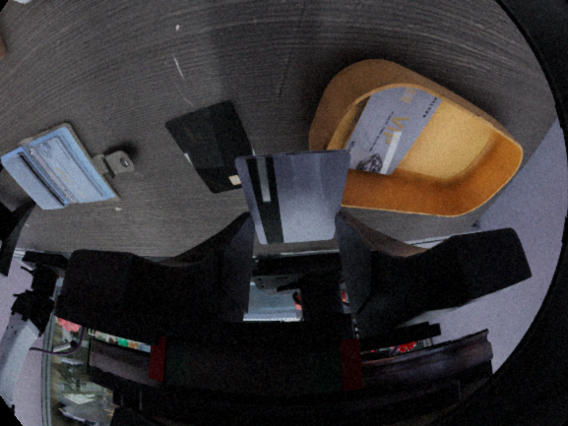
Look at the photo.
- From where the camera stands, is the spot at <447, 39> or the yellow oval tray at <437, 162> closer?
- the spot at <447, 39>
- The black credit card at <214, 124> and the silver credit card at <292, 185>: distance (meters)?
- about 0.078 metres
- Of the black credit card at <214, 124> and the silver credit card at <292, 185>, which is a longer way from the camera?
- the black credit card
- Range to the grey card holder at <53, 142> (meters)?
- about 0.134 metres
